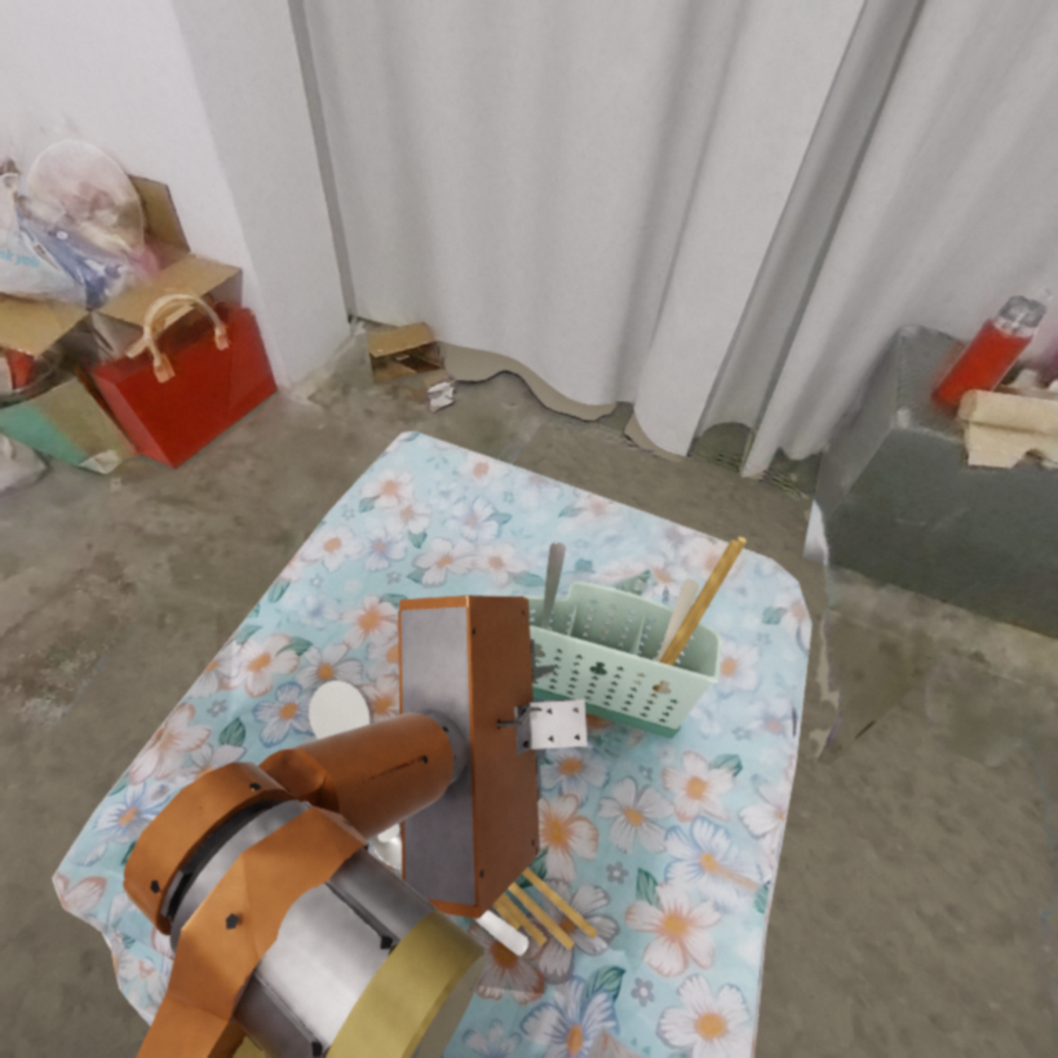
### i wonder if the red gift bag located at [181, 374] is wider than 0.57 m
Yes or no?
no

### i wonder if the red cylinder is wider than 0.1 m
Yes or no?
no

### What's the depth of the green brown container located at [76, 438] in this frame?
1.4 m

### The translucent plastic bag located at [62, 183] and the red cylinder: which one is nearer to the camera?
the red cylinder

